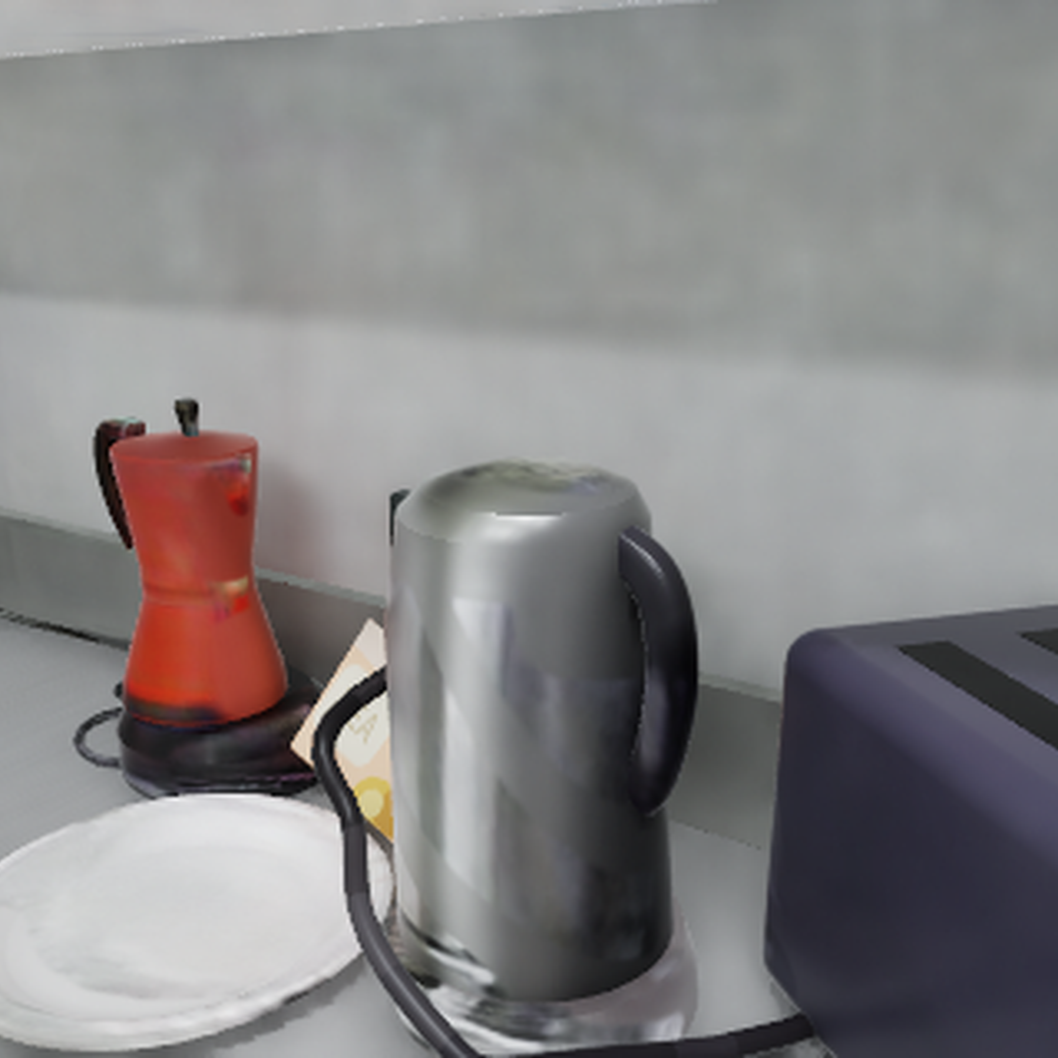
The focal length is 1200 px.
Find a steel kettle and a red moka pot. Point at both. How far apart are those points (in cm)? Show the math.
Steel kettle: pixel (517, 603), depth ≈ 51.2 cm
Red moka pot: pixel (186, 626), depth ≈ 79.7 cm
Difference across the image ≈ 21.8 cm
Depth difference = 79.7 - 51.2 = 28.5 cm
Distance = sqrt(difference across the image^2 + depth difference^2) = sqrt(21.8^2 + 28.5^2) = 35.9 cm
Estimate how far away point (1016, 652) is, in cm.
53.4
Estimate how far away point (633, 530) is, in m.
0.53
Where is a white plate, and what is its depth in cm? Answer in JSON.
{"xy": [200, 950], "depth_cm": 63.8}
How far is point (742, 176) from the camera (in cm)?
66.6
